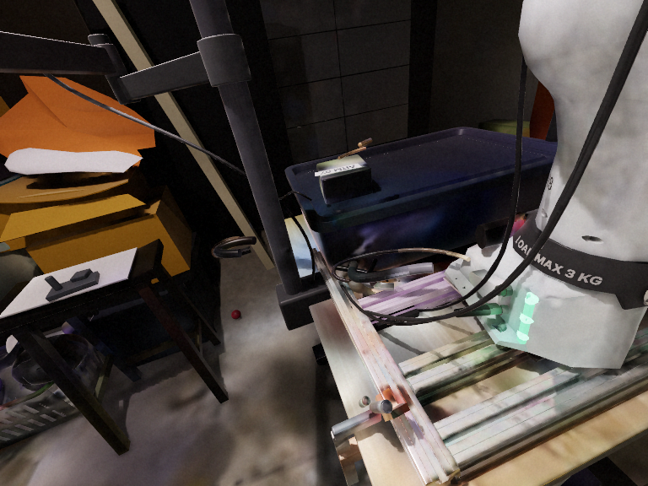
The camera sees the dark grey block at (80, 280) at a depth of 76.4 centimetres.
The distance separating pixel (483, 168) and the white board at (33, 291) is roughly 129.0 centimetres.
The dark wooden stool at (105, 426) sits 93.3 centimetres from the camera.
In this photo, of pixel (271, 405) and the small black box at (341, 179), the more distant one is pixel (271, 405).
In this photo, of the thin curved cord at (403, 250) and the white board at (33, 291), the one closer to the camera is the thin curved cord.
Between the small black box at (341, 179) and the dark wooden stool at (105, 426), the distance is 122.9 centimetres.
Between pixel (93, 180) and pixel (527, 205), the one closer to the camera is pixel (527, 205).
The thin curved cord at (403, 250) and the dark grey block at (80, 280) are 92.7 centimetres apart.
